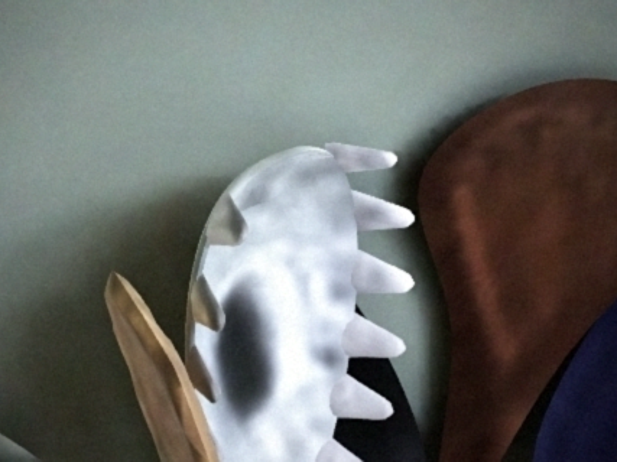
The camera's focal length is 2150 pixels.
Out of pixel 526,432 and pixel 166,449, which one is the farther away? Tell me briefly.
I think pixel 526,432.

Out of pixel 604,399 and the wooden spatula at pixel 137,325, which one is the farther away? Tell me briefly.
I think pixel 604,399.

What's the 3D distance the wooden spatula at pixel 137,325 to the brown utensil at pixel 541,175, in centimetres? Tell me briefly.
The distance is about 11 centimetres.

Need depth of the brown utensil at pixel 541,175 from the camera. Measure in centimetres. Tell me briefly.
Roughly 47 centimetres.

